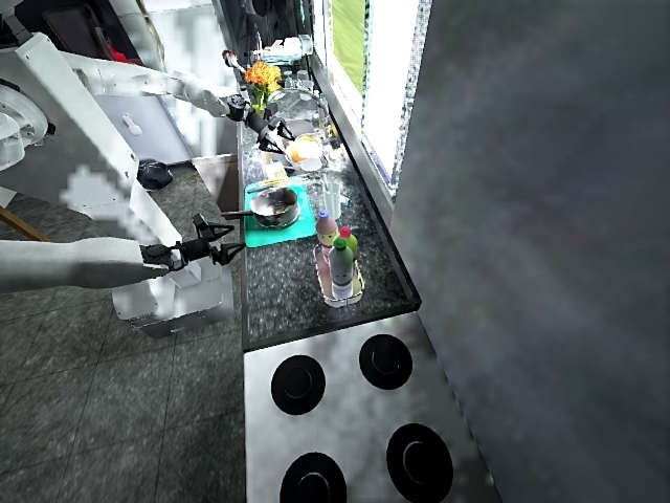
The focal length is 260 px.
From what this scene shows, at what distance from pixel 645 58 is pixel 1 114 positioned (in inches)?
46.47

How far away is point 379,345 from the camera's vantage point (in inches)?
30.04

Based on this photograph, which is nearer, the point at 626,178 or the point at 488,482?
the point at 626,178

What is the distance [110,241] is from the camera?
621 millimetres

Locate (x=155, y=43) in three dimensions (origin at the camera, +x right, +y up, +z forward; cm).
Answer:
(-121.2, 140.2, 176.8)

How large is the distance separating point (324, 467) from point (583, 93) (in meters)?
0.795

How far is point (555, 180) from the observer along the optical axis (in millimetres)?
321

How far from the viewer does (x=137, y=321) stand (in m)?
1.386

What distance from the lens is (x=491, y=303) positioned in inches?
19.26

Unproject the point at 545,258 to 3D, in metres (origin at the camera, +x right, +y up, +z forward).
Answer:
(0.287, -0.009, 0.357)

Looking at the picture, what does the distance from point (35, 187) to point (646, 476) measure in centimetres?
155.4

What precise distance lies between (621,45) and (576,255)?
208mm

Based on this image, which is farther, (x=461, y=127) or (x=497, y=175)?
(x=461, y=127)

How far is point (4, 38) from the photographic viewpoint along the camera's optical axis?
65.7 centimetres

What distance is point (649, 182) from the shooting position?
0.237m

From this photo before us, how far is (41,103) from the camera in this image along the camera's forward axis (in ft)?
2.383

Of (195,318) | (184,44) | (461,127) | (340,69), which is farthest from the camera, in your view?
(184,44)
